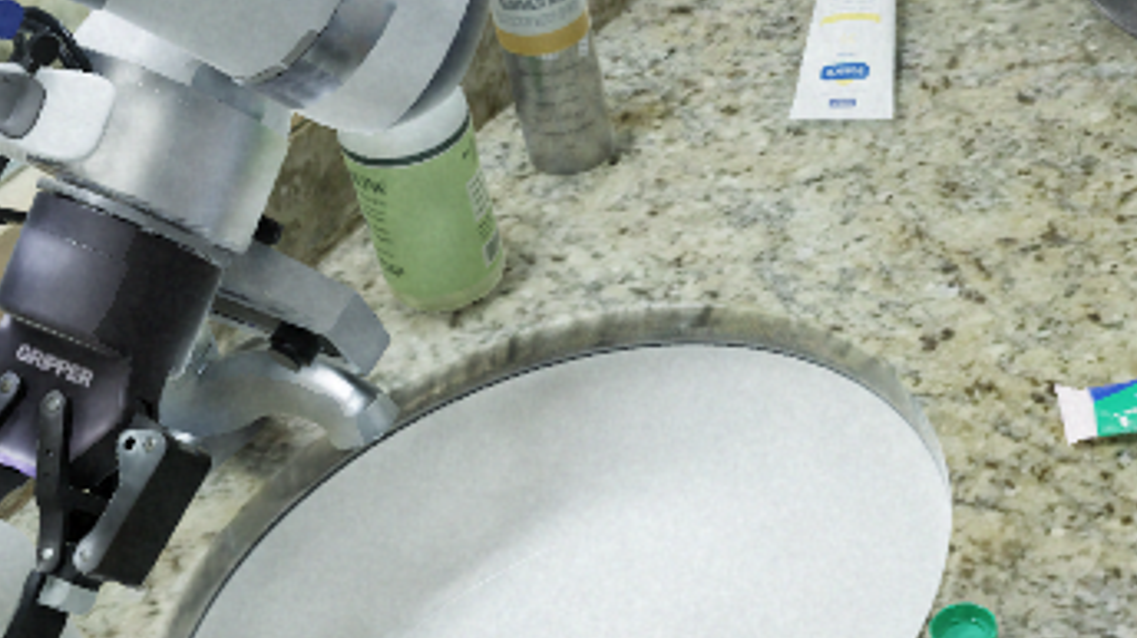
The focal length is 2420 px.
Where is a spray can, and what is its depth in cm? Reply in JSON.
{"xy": [537, 51], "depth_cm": 130.8}
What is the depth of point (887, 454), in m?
1.264
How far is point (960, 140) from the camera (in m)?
1.345
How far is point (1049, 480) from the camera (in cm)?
114.5
